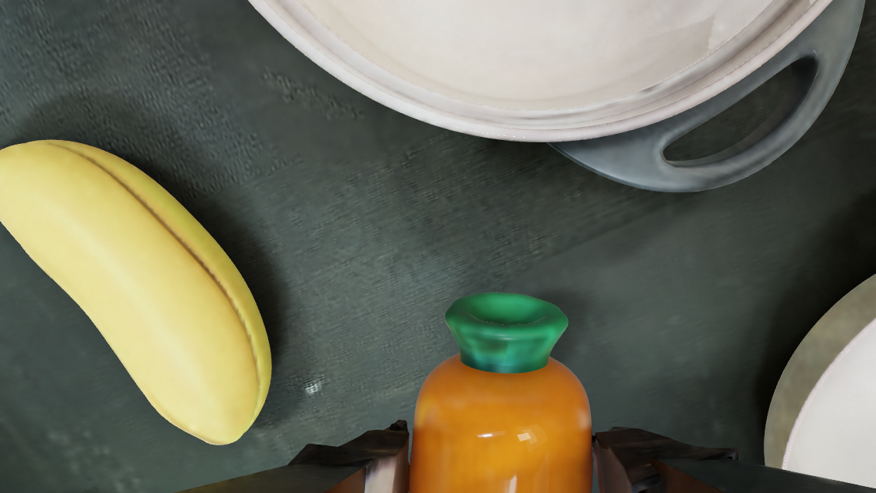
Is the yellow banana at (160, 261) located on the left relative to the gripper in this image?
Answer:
Yes.
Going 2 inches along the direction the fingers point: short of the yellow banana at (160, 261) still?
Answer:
No.
